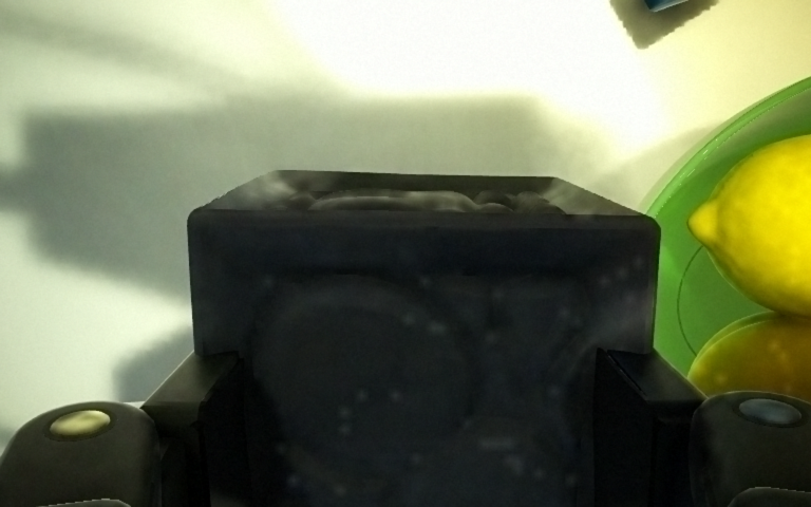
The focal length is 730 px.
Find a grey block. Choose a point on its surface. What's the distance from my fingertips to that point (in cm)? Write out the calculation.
Where the fingertips would meet: pixel (418, 378), depth ≈ 11.0 cm
Grey block: pixel (479, 286), depth ≈ 8.8 cm
Forward = object depth − fingertip depth = 8.8 − 11.0 = -2.2 cm
Right of the fingertips ≈ 0.7 cm
Down from the fingertips ≈ -1.5 cm
Total distance = √(forward² + right² + down²) = √((-2.2)² + 0.7² + (-1.5)²) = 2.8 cm
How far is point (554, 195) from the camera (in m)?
0.12
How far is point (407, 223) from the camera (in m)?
0.08
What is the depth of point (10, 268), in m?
0.25
